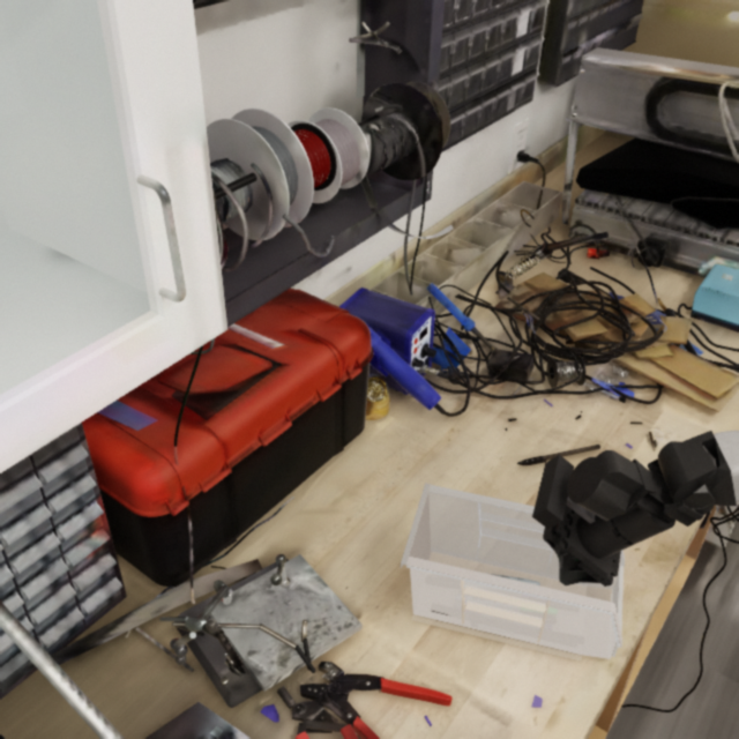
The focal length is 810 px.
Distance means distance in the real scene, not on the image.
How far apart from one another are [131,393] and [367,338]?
0.37m

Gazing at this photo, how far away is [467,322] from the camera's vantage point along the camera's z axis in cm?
156.7

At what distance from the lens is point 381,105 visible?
50.36 inches

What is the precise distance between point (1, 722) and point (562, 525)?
70.7 cm

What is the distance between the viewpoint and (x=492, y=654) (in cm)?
103.2

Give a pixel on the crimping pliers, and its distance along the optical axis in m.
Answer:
[314, 721], 0.943 m

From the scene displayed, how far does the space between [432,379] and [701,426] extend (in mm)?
476

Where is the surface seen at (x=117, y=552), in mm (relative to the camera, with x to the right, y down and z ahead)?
(-358, 259, 1142)

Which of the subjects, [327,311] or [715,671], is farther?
[715,671]

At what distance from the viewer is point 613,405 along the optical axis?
56.69 inches

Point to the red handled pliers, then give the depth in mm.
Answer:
[315, 692], 975 mm

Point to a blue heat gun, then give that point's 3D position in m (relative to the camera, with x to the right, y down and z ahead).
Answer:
[401, 370], at (0.053, 0.001, 1.358)

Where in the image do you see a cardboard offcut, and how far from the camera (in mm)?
(592, 331), 1551 mm

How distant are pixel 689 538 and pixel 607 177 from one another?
961 millimetres

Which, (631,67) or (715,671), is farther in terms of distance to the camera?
(715,671)

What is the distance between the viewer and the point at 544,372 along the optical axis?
1.48 metres

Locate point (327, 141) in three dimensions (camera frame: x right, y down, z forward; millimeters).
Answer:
(-60, -325, 1150)

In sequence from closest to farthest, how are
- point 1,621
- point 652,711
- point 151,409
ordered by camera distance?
point 1,621 → point 151,409 → point 652,711

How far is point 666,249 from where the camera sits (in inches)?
70.63

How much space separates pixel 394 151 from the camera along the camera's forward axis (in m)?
1.22

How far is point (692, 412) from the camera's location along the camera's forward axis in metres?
1.43
